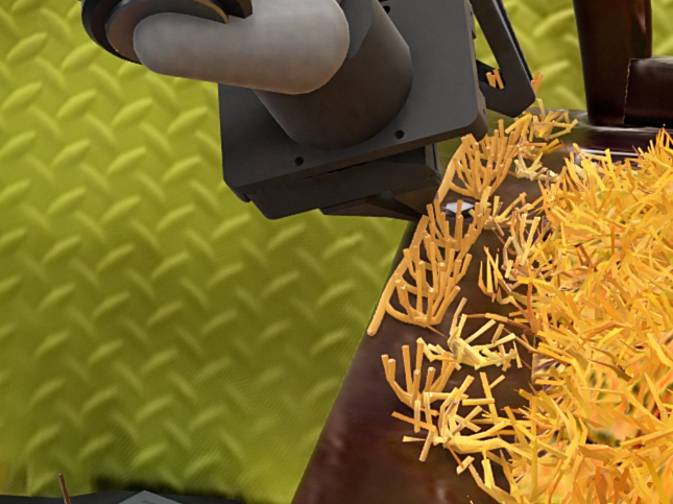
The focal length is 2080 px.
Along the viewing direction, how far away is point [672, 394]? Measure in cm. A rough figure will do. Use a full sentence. Looking through the camera, point [672, 394] is about 62 cm away.
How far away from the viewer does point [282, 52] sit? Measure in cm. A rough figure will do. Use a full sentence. In camera coordinates, point [282, 52] has a depth of 72 cm.
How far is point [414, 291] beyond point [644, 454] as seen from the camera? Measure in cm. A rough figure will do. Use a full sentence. Depth-wise, point [414, 291] exceeds point [644, 454] by 19 cm.
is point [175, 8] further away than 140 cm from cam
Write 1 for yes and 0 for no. 0
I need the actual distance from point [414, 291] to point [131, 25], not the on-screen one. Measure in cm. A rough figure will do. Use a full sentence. The distance from point [414, 291] to point [131, 25] is 16 cm.
